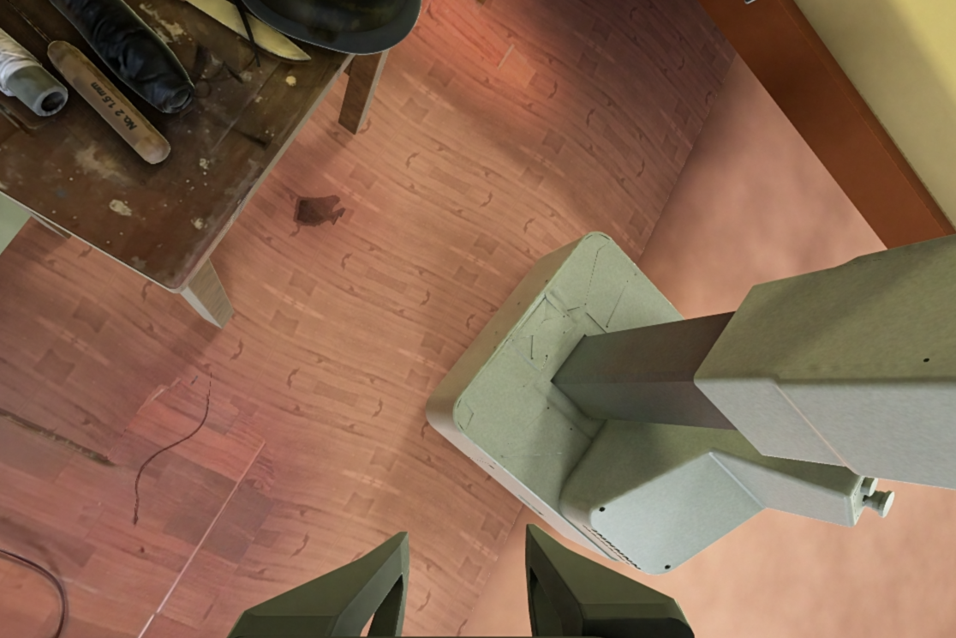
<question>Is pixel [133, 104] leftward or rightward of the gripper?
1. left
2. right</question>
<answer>1.</answer>
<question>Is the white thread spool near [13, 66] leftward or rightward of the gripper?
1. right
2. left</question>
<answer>2.</answer>
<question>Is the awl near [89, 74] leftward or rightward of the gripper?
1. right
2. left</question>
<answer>2.</answer>
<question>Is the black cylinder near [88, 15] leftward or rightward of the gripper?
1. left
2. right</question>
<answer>1.</answer>
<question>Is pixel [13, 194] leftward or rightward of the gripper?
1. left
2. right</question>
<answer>1.</answer>
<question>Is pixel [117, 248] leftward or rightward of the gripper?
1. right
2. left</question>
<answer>2.</answer>
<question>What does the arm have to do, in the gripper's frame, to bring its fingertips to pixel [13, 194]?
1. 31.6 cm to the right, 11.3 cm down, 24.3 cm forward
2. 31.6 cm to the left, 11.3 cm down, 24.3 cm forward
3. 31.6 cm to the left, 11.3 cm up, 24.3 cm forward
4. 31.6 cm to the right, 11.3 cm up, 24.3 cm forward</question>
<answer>3.</answer>
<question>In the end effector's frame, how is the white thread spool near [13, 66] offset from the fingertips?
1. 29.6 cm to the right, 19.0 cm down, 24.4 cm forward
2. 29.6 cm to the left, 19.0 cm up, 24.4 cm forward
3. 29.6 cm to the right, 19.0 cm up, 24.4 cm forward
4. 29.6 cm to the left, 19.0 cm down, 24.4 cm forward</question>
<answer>2.</answer>
